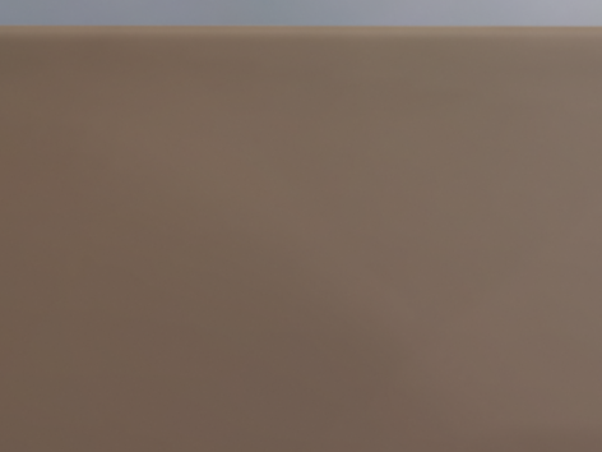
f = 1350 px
I want the depth gap: how far behind point (457, 351) is point (221, 4) in cm? Tell me briefly.
Answer:
From the camera, point (221, 4) is more distant than point (457, 351) by 10.0 centimetres.
I want the depth gap: how far behind point (216, 227) is point (72, 8) in cm? Tell me briefly.
Answer:
From the camera, point (72, 8) is more distant than point (216, 227) by 9.8 centimetres.
Less than 3 centimetres from the camera: is that where point (38, 303) is? Return a boolean.
Answer:
False
